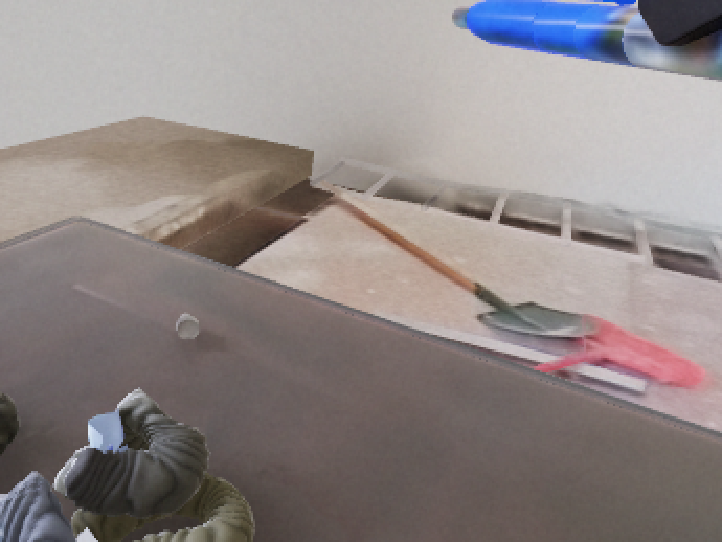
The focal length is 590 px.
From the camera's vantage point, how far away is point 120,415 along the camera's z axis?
0.659 feet

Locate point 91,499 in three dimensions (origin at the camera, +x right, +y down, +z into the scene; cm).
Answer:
(-8.9, 7.4, 17.9)

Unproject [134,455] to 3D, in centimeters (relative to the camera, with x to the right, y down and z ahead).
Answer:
(-7.8, 6.2, 18.9)

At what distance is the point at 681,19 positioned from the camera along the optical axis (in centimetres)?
10.7

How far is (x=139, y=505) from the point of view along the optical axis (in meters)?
0.18

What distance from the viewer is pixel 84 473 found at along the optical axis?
0.18 m

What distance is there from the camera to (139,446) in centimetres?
21.1

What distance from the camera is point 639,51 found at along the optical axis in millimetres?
120

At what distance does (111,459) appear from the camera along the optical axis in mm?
182

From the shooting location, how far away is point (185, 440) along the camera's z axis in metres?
0.20

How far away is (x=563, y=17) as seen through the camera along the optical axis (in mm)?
132

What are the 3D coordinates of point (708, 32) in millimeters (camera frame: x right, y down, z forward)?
(54, -39, 107)
